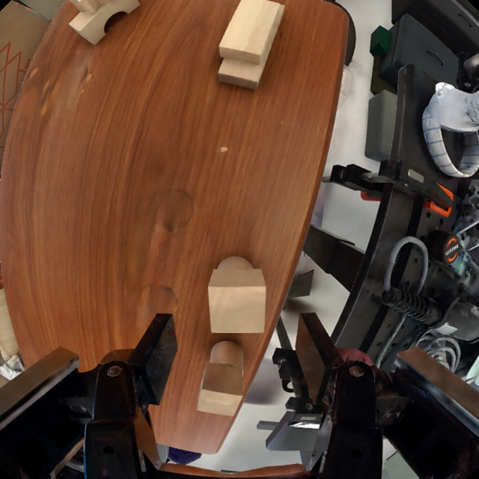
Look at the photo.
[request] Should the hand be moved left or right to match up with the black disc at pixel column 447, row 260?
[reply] Right
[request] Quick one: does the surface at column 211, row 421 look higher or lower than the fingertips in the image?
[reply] Lower
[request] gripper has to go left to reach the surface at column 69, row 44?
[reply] Yes
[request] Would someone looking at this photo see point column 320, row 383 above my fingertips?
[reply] No
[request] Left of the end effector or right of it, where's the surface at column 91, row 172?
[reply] Left
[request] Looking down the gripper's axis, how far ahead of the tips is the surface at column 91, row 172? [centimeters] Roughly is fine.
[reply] ~7 centimeters
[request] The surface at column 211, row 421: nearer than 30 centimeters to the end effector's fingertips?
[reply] Yes
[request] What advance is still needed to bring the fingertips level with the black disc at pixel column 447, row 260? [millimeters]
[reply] ~58 millimeters
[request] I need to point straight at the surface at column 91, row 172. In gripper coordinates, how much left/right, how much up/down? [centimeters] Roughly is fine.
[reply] Left by 12 centimeters / up by 9 centimeters
